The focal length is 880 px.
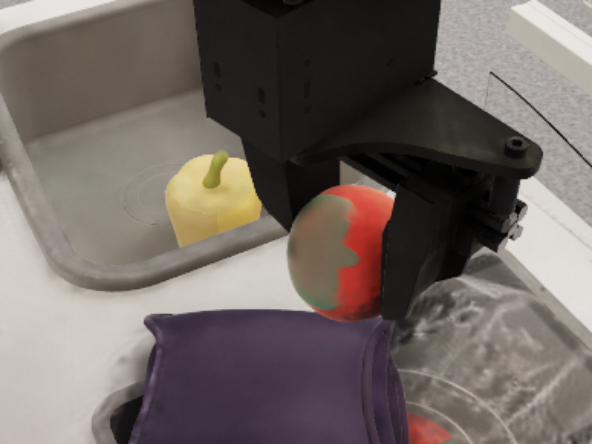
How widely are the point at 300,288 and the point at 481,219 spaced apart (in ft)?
0.222

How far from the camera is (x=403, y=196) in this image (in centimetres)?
20.9

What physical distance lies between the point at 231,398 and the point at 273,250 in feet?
0.315

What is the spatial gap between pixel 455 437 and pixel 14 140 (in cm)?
27.3

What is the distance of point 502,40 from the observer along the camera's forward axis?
169.8 cm

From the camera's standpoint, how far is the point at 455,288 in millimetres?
370

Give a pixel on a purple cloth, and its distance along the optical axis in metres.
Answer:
(239,406), 0.314 metres

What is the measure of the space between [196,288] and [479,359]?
0.123 metres

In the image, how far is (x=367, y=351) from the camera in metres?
0.325

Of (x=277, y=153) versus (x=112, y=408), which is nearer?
(x=277, y=153)

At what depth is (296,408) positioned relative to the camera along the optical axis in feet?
1.024

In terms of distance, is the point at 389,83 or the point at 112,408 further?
the point at 112,408

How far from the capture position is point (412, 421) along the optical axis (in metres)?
0.321

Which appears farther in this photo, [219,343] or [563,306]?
[563,306]

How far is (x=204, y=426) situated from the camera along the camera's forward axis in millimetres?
309

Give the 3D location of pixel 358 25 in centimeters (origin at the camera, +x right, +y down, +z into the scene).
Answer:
(1.3, -4.1, 18.5)

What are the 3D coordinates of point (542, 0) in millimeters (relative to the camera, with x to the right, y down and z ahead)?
(493, -442, 1803)

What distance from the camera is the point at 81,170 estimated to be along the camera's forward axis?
1.776 ft
